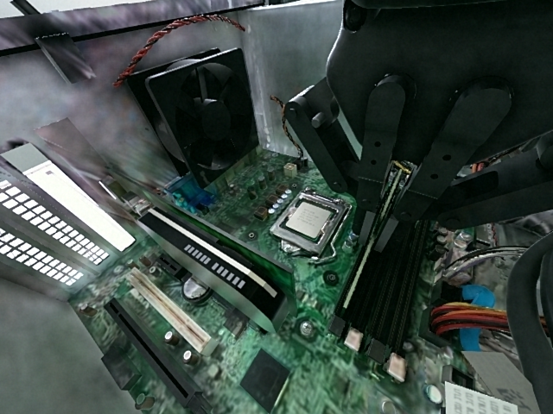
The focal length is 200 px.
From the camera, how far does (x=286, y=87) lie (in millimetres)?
214

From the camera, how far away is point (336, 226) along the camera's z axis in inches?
6.99

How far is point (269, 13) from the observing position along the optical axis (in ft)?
0.58

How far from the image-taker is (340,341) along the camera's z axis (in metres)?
0.12

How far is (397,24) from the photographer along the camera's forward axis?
64 mm

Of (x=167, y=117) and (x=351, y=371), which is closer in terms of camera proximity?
(x=351, y=371)

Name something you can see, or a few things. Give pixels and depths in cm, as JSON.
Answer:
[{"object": "graphics card", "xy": [225, 260], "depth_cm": 8.6}, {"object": "green memory module", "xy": [384, 209], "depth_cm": 14.9}, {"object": "processor", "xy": [304, 216], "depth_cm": 18.0}]

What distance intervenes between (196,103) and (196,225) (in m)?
0.12

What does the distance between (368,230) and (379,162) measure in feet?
0.18

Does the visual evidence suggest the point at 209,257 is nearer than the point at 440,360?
Yes

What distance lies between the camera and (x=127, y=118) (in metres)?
0.15

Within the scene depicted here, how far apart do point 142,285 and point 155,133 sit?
4.68 inches

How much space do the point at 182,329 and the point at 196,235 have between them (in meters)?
0.07

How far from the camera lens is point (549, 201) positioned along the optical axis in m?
0.07

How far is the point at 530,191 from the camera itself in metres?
0.07

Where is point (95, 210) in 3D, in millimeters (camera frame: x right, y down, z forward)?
(-245, 4, 273)

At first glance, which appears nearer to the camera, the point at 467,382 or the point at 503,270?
the point at 467,382

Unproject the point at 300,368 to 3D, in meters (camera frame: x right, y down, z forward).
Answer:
(0.013, 0.091, 0.113)
